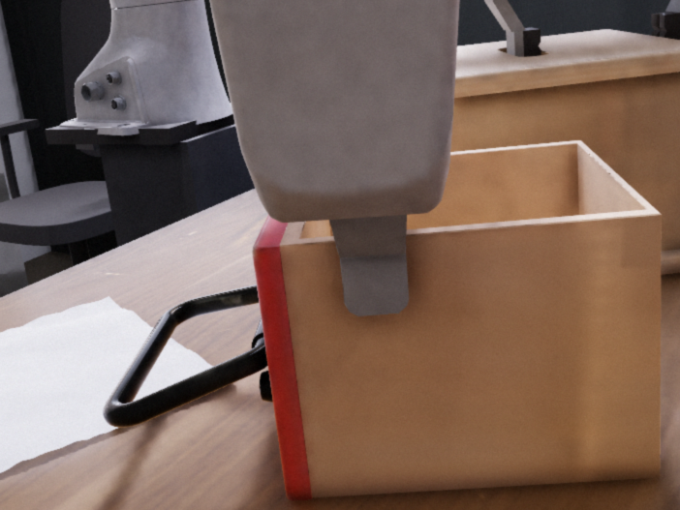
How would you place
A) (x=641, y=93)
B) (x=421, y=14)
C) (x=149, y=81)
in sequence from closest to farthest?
(x=421, y=14) < (x=641, y=93) < (x=149, y=81)

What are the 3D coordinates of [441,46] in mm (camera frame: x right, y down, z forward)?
(18, -36, 155)

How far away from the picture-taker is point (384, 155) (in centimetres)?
16.0

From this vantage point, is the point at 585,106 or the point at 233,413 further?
the point at 585,106

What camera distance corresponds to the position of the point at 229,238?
60.5cm

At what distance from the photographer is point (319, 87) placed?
15.7 cm

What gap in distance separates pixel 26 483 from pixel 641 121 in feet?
1.055

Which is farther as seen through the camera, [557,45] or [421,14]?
[557,45]

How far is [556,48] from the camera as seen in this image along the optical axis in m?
0.484

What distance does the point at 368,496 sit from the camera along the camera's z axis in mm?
292

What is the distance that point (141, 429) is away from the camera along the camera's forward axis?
1.160 ft

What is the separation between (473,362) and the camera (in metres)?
0.277

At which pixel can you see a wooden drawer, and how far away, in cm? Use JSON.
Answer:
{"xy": [435, 402], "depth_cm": 28.2}

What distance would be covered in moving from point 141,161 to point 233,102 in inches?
36.59

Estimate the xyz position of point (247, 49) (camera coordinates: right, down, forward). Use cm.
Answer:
(-1.6, -3.6, 15.7)

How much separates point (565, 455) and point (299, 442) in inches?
3.34

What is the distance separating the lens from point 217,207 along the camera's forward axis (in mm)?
692

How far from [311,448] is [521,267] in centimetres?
9.0
